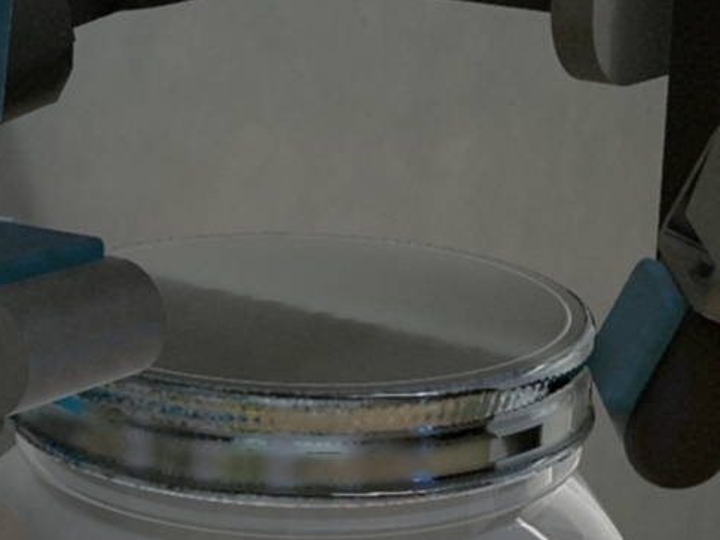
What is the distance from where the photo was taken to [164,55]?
1276 millimetres

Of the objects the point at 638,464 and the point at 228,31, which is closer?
the point at 638,464

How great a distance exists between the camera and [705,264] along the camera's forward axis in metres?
0.318

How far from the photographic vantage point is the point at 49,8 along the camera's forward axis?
0.879 metres

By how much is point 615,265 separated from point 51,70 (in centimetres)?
88.5

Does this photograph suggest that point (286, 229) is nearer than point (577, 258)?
Yes

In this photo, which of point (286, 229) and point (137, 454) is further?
point (286, 229)

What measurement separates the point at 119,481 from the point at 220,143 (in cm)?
102.9

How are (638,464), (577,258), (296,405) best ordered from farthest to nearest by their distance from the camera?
(577,258) → (638,464) → (296,405)

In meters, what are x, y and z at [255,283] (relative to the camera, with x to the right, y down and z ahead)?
(-0.016, 0.002, 0.346)

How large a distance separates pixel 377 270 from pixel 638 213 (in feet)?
4.585

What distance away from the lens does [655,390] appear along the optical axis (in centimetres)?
31.3

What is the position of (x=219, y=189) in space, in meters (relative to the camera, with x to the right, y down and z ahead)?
(-0.081, -0.046, 1.333)

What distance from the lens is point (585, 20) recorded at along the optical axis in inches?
28.42

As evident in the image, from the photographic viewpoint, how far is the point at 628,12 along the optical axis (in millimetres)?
739

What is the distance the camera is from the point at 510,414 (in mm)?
309

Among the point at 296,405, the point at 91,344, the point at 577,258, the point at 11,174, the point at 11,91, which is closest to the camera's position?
the point at 91,344

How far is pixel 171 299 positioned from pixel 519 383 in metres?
0.057

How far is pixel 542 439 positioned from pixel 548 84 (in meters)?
1.302

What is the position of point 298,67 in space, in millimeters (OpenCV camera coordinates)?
(-36, -119, 1374)

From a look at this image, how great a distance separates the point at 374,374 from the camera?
1.000ft

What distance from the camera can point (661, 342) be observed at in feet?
1.024

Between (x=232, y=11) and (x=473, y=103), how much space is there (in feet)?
0.863
